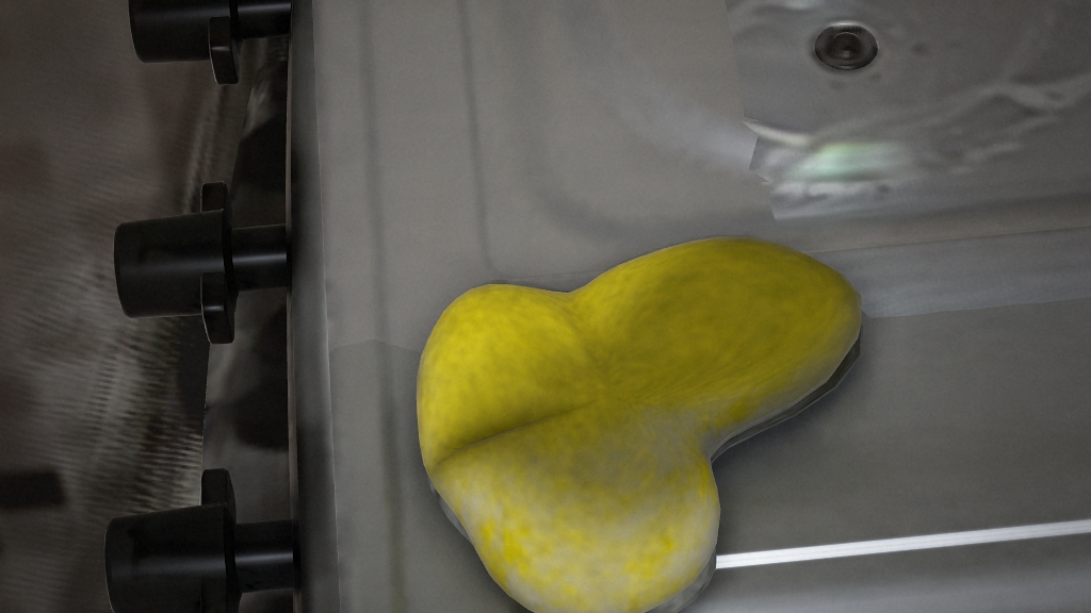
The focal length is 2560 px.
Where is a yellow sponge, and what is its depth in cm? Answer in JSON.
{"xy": [577, 441], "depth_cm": 51.8}
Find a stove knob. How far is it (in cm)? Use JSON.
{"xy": [204, 270], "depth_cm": 61.2}
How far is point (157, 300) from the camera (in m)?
0.61
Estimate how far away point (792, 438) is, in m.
0.54
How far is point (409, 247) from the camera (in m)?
0.57
